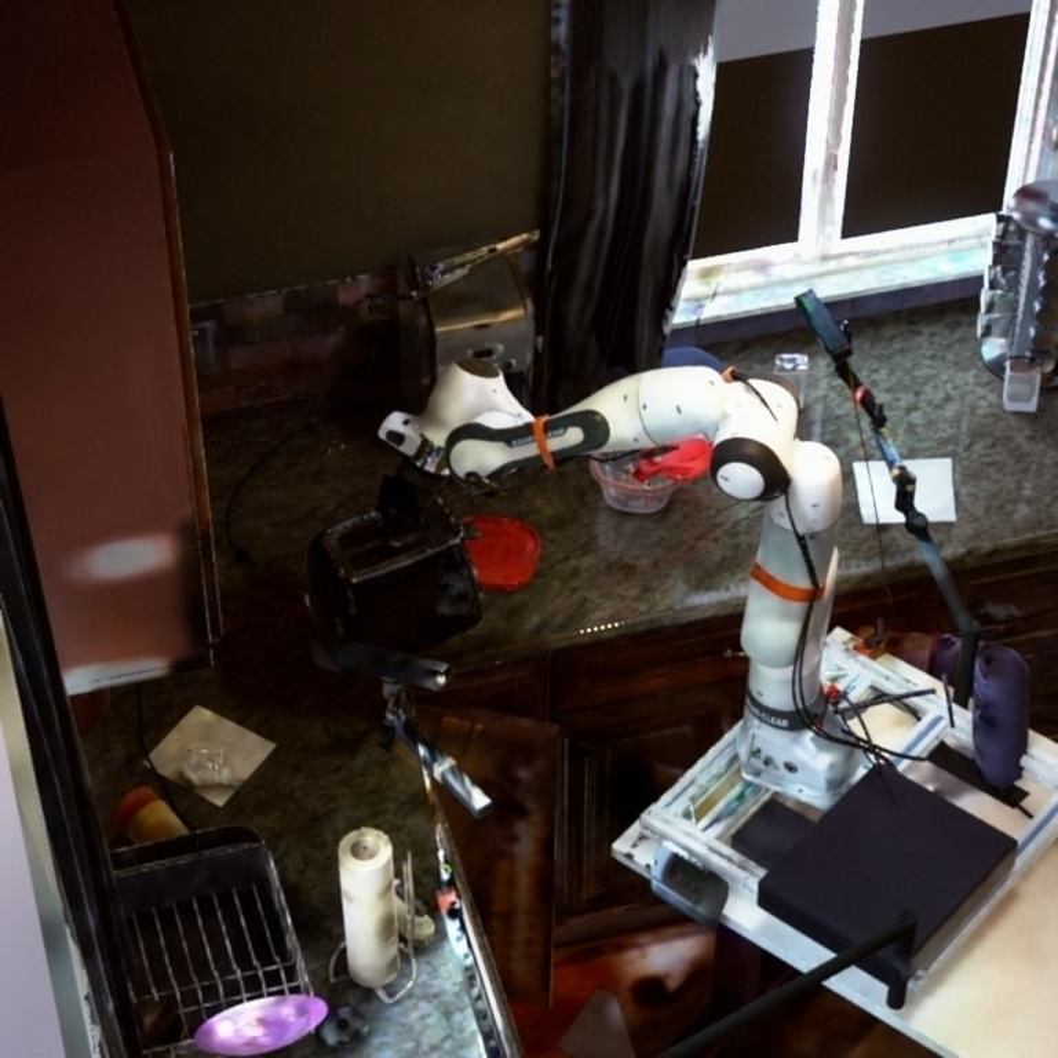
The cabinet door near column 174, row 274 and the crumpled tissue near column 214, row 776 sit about 1.2m from each other.
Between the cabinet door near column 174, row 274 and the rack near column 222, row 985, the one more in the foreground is the cabinet door.
